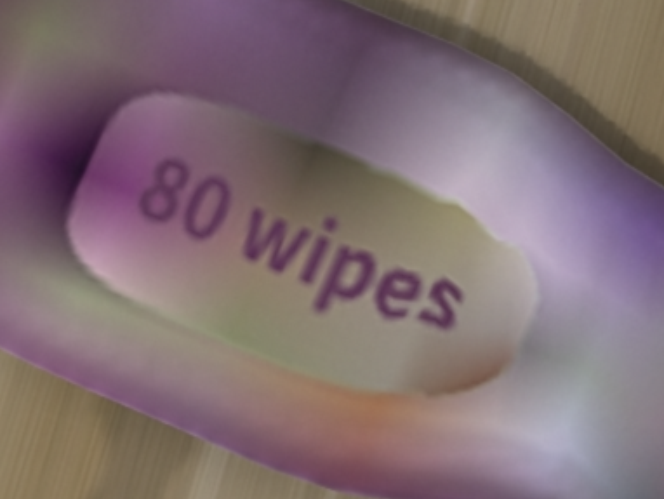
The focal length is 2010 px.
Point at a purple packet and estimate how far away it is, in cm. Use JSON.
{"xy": [437, 320], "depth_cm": 46.1}
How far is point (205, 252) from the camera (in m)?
0.486
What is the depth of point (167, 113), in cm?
49.7
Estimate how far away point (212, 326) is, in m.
0.481
